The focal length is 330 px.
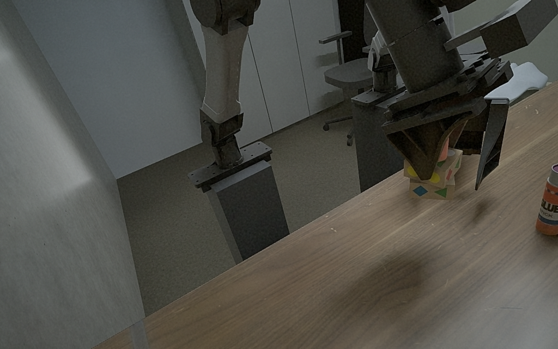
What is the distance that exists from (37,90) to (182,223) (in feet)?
3.468

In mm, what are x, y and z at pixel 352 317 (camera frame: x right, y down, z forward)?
(89, 174, 401)

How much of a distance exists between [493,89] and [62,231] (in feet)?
3.920

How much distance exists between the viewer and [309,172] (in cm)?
230.8

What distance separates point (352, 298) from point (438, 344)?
4.16 inches

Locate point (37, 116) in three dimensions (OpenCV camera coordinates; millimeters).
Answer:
(-1038, -249, 1414)

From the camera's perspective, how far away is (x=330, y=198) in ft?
6.611

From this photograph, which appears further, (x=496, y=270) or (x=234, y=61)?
(x=234, y=61)

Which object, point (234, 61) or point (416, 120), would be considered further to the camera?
point (234, 61)

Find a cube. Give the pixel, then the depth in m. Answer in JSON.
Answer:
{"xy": [444, 181], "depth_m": 0.375}

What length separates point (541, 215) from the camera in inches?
17.02

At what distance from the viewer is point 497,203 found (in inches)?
19.89

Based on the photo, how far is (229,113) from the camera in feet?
2.158

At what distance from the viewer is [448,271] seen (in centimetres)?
42.5

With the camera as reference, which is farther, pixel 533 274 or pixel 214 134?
pixel 214 134

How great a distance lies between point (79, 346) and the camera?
801mm

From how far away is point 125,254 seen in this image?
1.781 metres

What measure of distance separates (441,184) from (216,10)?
37.7cm
